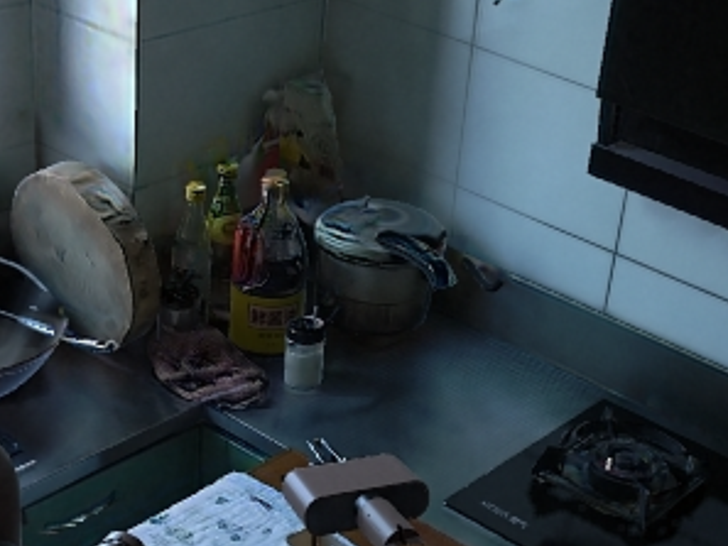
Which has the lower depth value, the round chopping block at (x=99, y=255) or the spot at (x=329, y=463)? The spot at (x=329, y=463).
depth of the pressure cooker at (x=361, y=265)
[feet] Approximately 8.6 ft.
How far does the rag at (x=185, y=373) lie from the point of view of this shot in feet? Approximately 8.2 ft.
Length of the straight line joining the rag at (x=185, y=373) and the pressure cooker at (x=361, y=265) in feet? Approximately 1.1 ft.
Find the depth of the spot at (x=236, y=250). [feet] Approximately 8.3 ft.
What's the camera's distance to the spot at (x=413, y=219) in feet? Approximately 8.8 ft.
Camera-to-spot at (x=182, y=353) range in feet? Approximately 8.4 ft.
